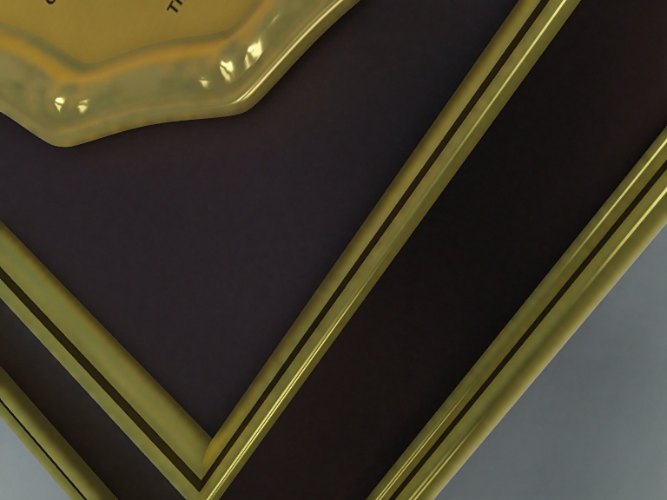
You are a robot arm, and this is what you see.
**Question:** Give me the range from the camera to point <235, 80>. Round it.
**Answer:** 12cm

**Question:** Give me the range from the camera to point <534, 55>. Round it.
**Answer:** 10cm

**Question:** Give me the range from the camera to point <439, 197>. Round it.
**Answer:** 11cm

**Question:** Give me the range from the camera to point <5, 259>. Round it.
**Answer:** 15cm

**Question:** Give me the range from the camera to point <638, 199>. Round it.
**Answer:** 10cm

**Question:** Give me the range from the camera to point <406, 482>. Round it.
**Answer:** 12cm

